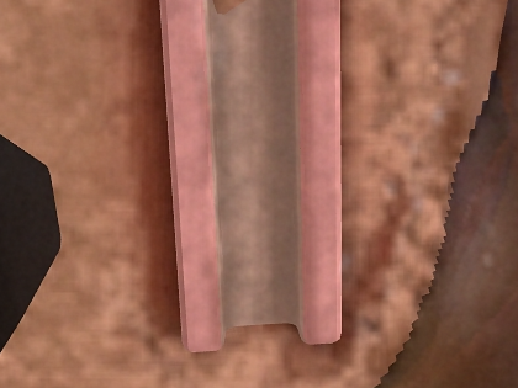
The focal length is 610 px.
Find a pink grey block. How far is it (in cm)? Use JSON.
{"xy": [279, 68], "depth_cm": 16.8}
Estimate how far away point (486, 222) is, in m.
0.191
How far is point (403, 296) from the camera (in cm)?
18.6
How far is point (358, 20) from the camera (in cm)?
16.8
